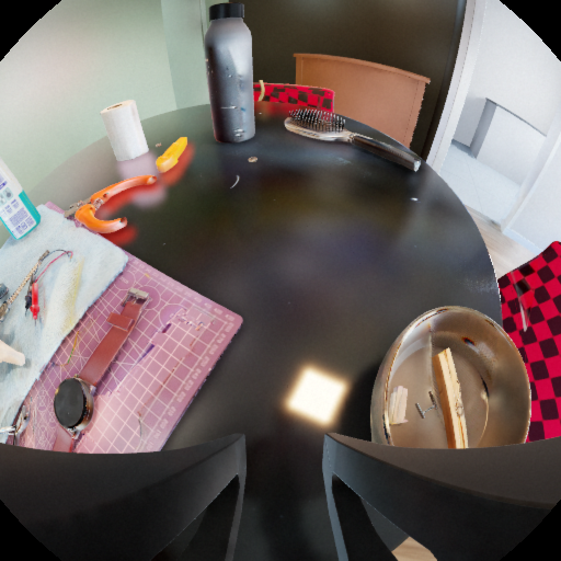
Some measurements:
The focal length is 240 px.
camera depth of the burgundy strap round watch near (x=68, y=410): 10.6 cm.
distance from camera to the surface at (x=342, y=492): 4.5 cm.
the white toilet paper roll near (x=126, y=148) distance from lens: 31.9 cm.
the black flask near (x=227, y=113) distance from viewpoint: 29.7 cm.
more distant of the surface at (x=346, y=361) / the surface at (x=258, y=213): The surface at (x=258, y=213).
the surface at (x=159, y=321) camera distance: 16.4 cm.
